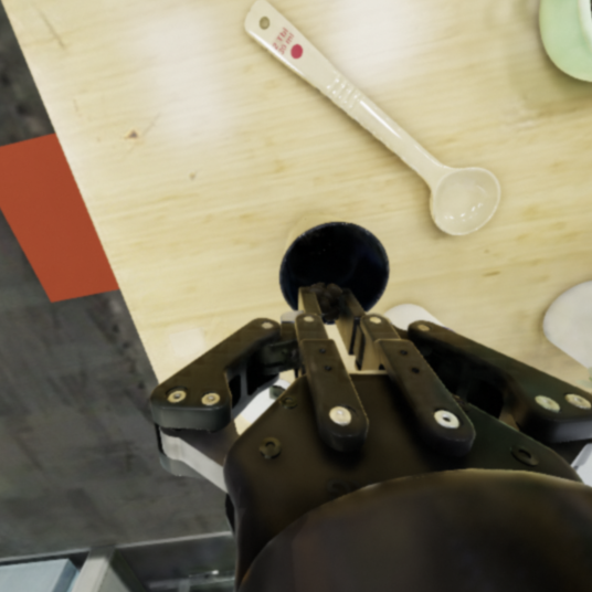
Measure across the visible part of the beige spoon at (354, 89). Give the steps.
Real size ≈ 29.7 cm
Opposite edges: (265, 0), (486, 221)
Size in the image = sqrt((486 - 265)^2 + (221 - 0)^2) = 313 px
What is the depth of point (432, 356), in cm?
12.7
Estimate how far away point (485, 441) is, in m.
0.07
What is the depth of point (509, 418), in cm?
8.9
